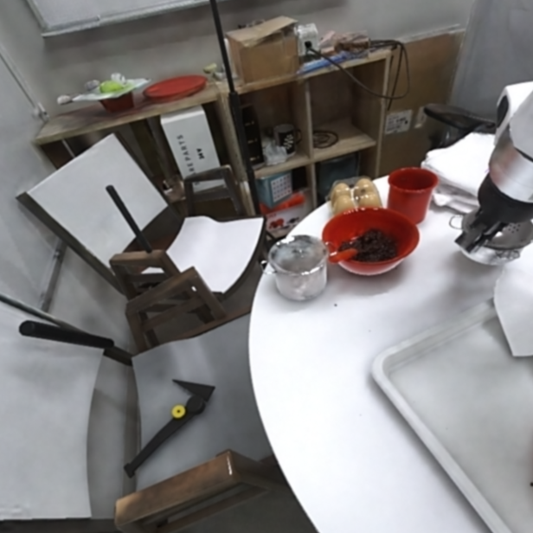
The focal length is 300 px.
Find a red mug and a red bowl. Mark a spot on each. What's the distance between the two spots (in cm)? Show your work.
Red mug: at (416, 196), depth ≈ 54.8 cm
Red bowl: at (375, 217), depth ≈ 56.7 cm
Difference in the image plane ≈ 7.7 cm
Depth difference = 56.7 - 54.8 = 1.9 cm
Total distance = sqrt(difference in the image plane^2 + depth difference^2) = sqrt(7.7^2 + 1.9^2) = 7.9 cm
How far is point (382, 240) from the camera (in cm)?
56.1
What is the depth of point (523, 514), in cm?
29.4
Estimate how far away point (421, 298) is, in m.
0.48
